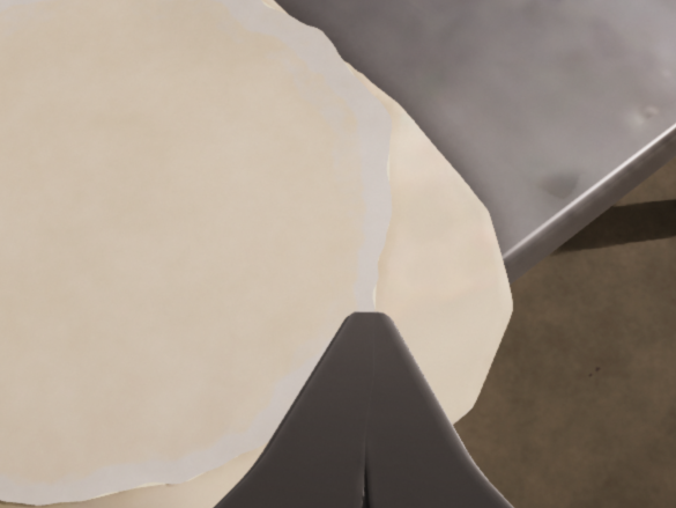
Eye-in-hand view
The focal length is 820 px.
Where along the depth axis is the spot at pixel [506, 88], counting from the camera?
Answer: 30.5 cm.
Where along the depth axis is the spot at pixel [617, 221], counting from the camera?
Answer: 96.6 cm.
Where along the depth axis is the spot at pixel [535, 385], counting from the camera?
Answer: 89.6 cm.
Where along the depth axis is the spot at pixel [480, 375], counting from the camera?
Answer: 26.2 cm.
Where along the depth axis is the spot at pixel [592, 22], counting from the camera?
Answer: 31.6 cm.
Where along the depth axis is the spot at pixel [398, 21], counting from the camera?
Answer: 32.0 cm.
